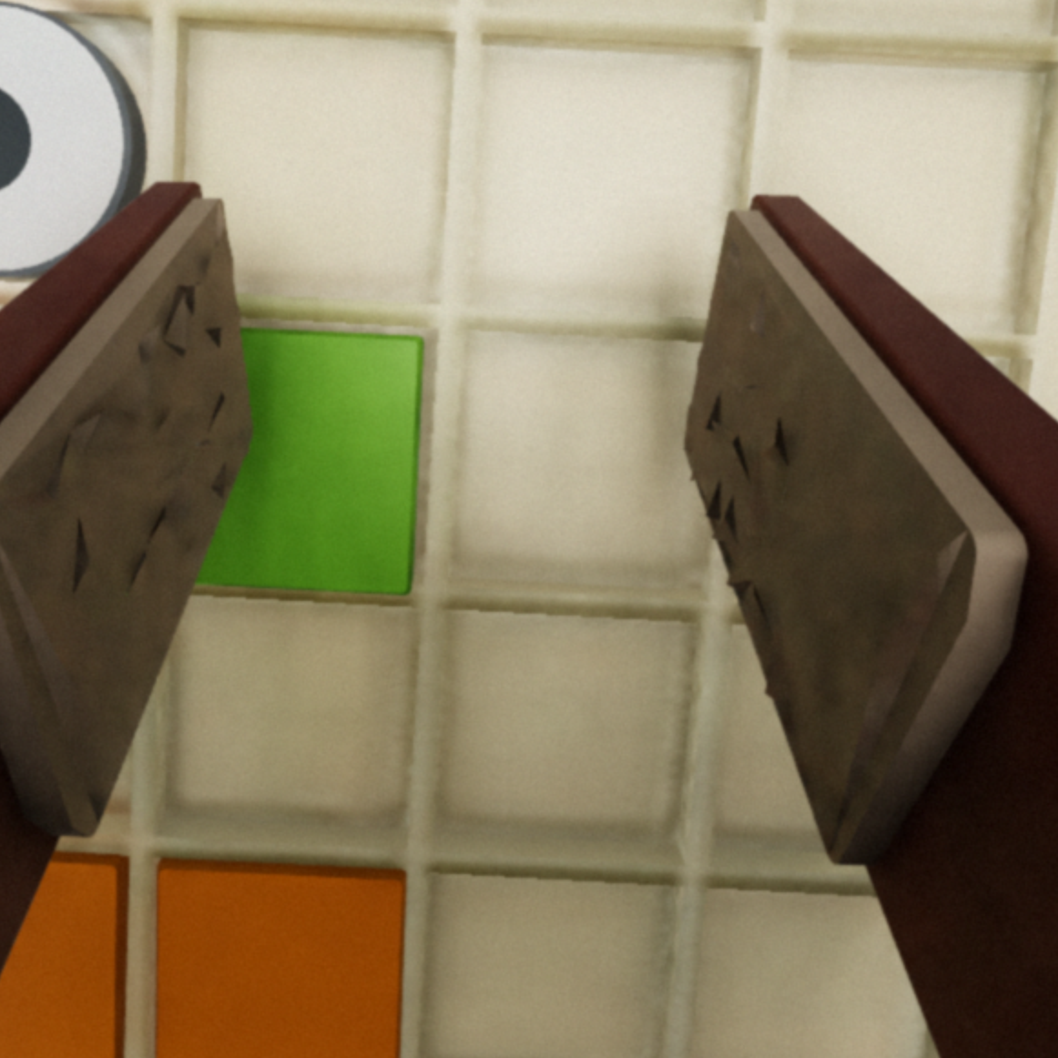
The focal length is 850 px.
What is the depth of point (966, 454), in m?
0.037
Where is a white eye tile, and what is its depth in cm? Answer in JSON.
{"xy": [59, 146], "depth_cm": 8.2}
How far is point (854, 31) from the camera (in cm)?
8.1
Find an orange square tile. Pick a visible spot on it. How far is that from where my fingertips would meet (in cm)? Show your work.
Where the fingertips would meet: pixel (470, 329), depth ≈ 7.2 cm
Orange square tile: pixel (255, 947), depth ≈ 8.9 cm
Forward = object depth − fingertip depth = 8.9 − 7.2 = 1.7 cm
Right of the fingertips ≈ -2.2 cm
Down from the fingertips ≈ 6.3 cm
Distance = √(forward² + right² + down²) = √(1.7² + (-2.2)² + 6.3²) = 6.9 cm
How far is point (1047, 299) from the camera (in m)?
0.083
